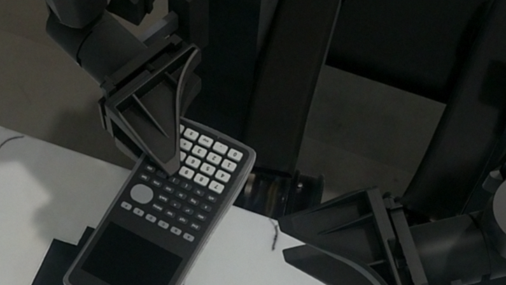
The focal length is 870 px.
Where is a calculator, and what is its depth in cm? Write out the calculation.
Position in the image: (180, 211)
Opposite edges: (117, 194), (204, 247)
Size in pixels = sqrt((204 - 117)**2 + (247 - 194)**2) = 102 px
Actual size ~ 8.8 cm
Depth = focal length * actual size / size in pixels = 870 * 8.8 / 102 = 75.1 cm
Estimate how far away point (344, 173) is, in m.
1.797
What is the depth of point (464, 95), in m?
1.219
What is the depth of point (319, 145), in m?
1.832
